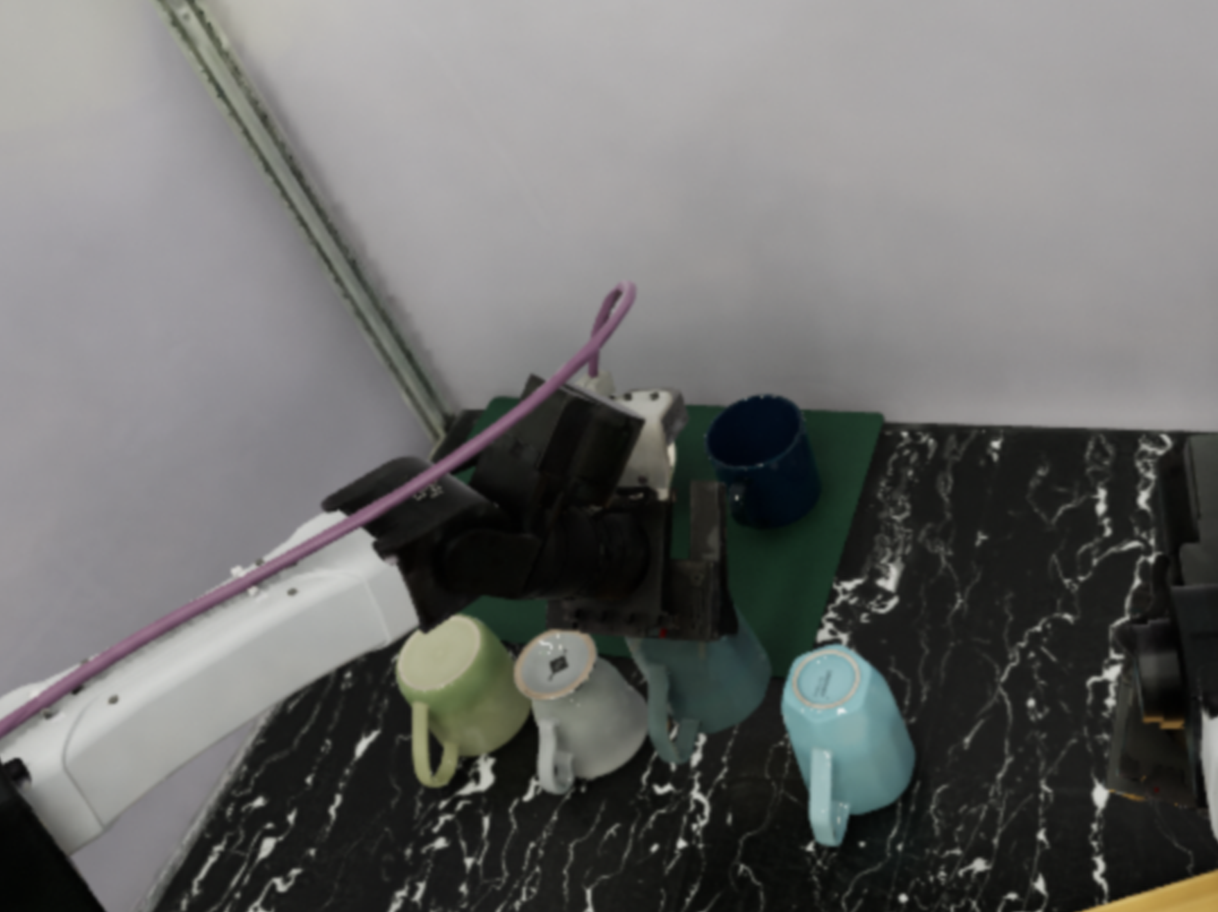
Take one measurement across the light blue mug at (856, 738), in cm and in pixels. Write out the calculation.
Actual size ~ 8.0 cm
Opposite edges: (794, 755), (905, 726)
Apparent size = sqrt((905 - 794)**2 + (755 - 726)**2) = 115 px
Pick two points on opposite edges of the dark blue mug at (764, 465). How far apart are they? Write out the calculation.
Actual size ~ 12.1 cm
Opposite edges: (742, 398), (785, 526)
Apparent size = sqrt((785 - 742)**2 + (526 - 398)**2) = 135 px
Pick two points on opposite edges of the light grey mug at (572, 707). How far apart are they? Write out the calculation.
Actual size ~ 8.6 cm
Opposite edges: (534, 717), (638, 692)
Apparent size = sqrt((638 - 534)**2 + (717 - 692)**2) = 107 px
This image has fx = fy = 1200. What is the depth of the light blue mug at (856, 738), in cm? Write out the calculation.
Depth = focal length * actual size / apparent size = 1200 * 8.0 / 115 = 83.5 cm
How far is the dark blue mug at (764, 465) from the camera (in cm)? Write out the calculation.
Depth = focal length * actual size / apparent size = 1200 * 12.1 / 135 = 107.6 cm
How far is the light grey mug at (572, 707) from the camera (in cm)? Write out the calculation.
Depth = focal length * actual size / apparent size = 1200 * 8.6 / 107 = 96.4 cm
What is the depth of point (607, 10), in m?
0.929
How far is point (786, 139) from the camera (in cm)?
96.9
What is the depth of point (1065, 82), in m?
0.863
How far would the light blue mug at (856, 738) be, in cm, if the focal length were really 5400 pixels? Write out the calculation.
Depth = focal length * actual size / apparent size = 5400 * 8.0 / 115 = 375.7 cm
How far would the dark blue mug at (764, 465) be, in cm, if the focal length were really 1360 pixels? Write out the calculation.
Depth = focal length * actual size / apparent size = 1360 * 12.1 / 135 = 121.9 cm
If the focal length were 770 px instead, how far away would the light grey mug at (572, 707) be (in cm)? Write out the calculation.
Depth = focal length * actual size / apparent size = 770 * 8.6 / 107 = 61.9 cm
